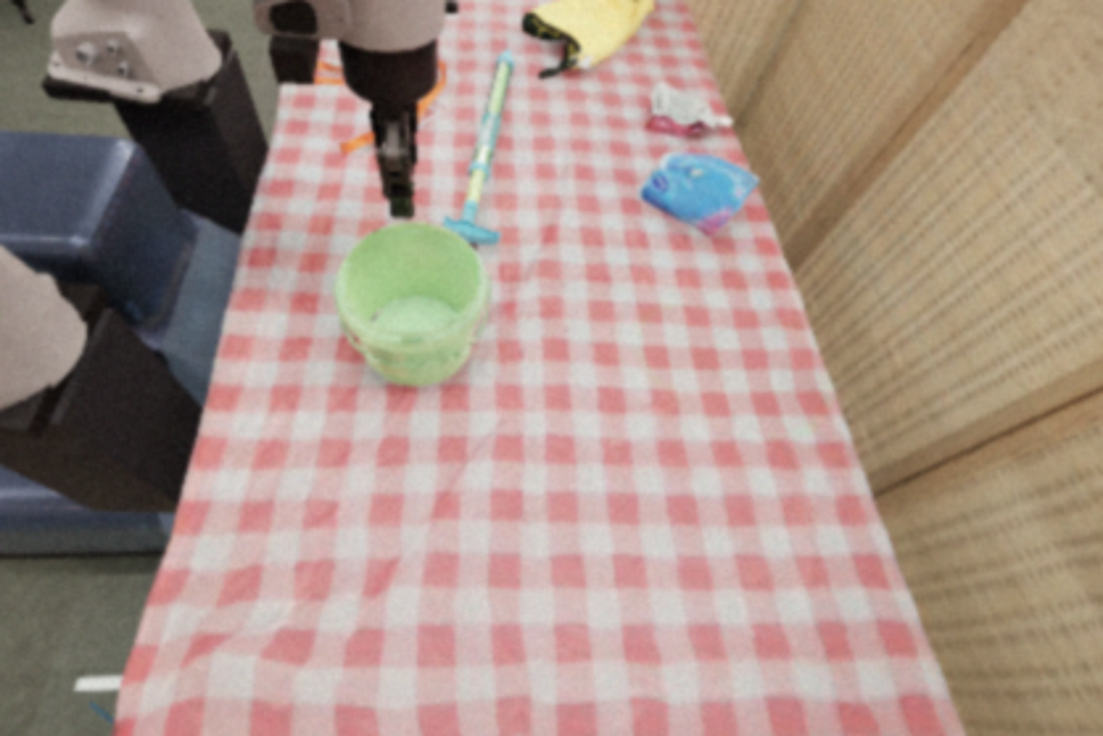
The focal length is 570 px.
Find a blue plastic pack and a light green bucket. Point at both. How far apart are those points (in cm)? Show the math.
Blue plastic pack: pixel (705, 201), depth ≈ 75.7 cm
Light green bucket: pixel (420, 341), depth ≈ 52.4 cm
Offset across the image ≈ 38.4 cm
Depth offset = 75.7 − 52.4 = 23.3 cm
Total distance = √(offset across the image² + depth offset²) = √(38.4² + 23.3²) = 44.9 cm
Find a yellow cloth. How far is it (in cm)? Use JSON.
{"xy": [573, 19], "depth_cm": 100.4}
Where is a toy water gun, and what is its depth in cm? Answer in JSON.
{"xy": [465, 228], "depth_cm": 73.1}
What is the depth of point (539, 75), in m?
0.942
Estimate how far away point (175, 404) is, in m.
0.784
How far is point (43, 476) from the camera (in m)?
0.701
